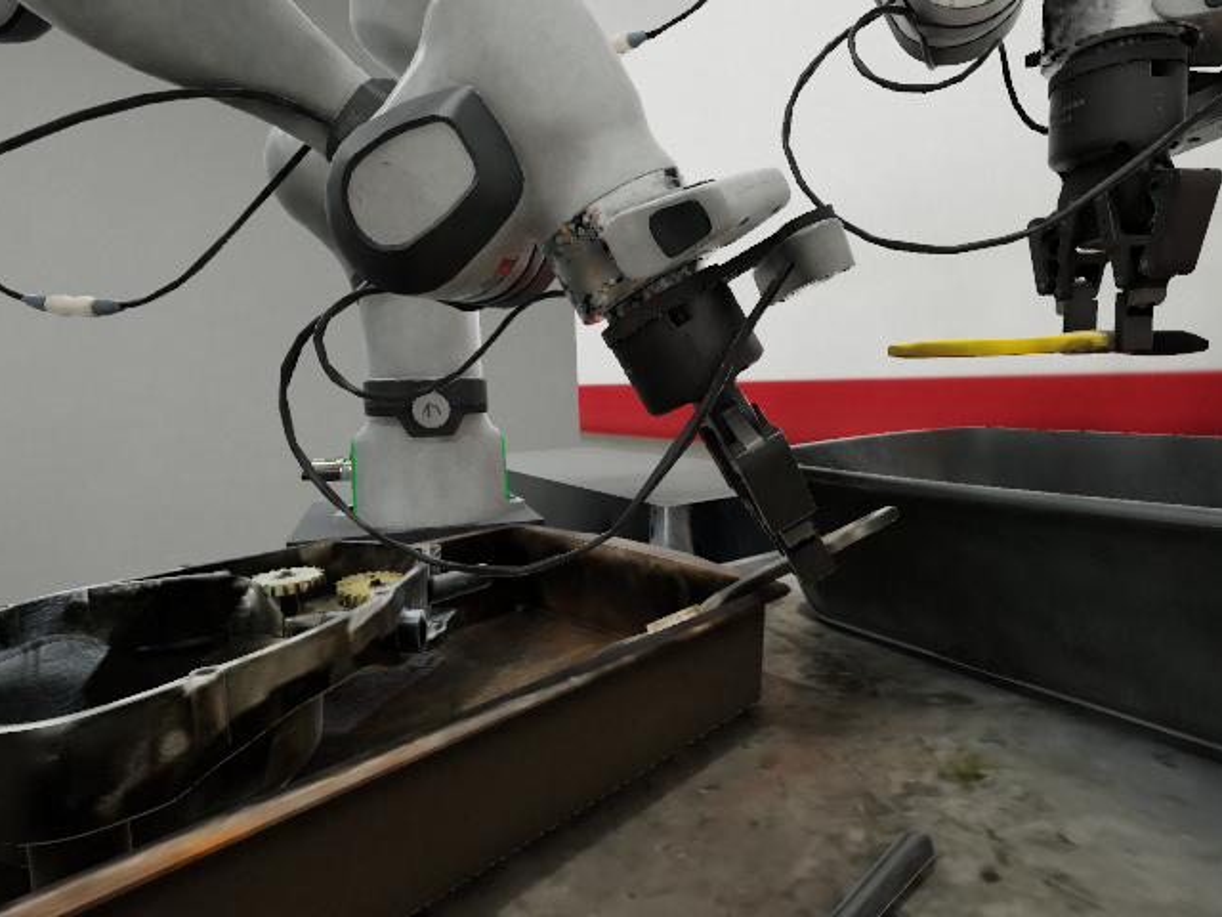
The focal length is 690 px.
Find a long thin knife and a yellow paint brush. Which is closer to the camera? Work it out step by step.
Long thin knife: pixel (915, 847), depth ~ 27.3 cm
Yellow paint brush: pixel (1058, 342), depth ~ 45.4 cm
Compare the depths: 27.3 < 45.4
Closer: long thin knife
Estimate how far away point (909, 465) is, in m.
0.69
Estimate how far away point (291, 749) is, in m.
0.32
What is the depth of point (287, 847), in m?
0.21
